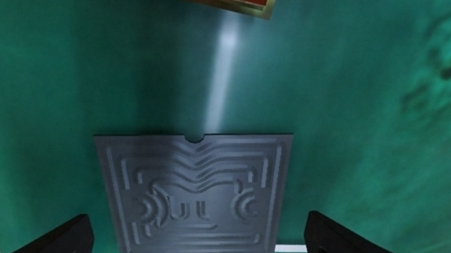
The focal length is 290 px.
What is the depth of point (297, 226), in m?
0.144
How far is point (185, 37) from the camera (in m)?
0.097
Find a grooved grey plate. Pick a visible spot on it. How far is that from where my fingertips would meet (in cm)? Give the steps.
Where the fingertips would meet: pixel (200, 224), depth ≈ 11.7 cm
Grooved grey plate: pixel (240, 184), depth ≈ 12.7 cm
Forward = object depth - fingertip depth = 12.7 - 11.7 = 1.0 cm
Right of the fingertips ≈ 1.7 cm
Down from the fingertips ≈ -1.6 cm
Straight-line distance = sqrt(forward^2 + right^2 + down^2) = sqrt(1.0^2 + 1.7^2 + (-1.6)^2) = 2.5 cm
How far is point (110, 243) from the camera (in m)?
0.148
